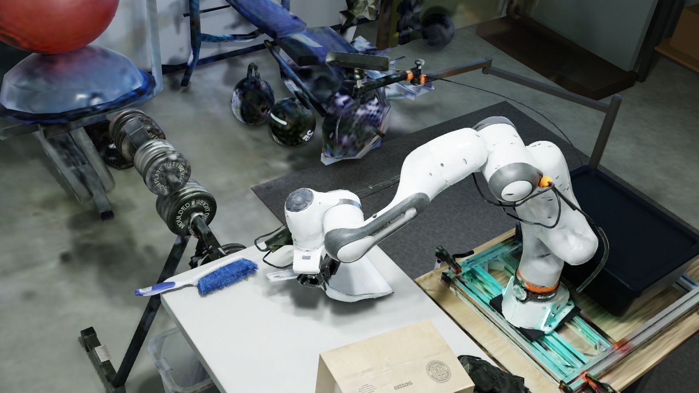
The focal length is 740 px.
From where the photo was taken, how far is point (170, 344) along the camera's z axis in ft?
8.009

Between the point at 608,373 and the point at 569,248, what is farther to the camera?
the point at 608,373

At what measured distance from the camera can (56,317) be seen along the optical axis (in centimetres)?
292.7

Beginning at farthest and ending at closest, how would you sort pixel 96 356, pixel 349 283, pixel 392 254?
pixel 392 254 > pixel 96 356 > pixel 349 283

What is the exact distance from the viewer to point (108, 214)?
10.996 feet

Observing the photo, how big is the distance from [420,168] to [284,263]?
60.5cm

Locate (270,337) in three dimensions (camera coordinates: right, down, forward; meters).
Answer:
(-0.198, 0.351, 1.837)

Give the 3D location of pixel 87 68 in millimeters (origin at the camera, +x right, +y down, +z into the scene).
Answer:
(-1034, -506, 2905)

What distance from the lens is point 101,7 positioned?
2.819m

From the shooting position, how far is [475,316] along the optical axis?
7.032ft

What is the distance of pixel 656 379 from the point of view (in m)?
2.933

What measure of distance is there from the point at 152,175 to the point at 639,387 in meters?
1.576

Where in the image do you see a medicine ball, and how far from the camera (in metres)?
(298,125), 3.826 metres

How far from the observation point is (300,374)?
175.7 cm

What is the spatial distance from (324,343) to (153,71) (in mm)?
1960

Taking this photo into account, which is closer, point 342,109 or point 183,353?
point 183,353

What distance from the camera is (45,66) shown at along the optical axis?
2.891 m

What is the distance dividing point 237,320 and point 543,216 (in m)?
0.803
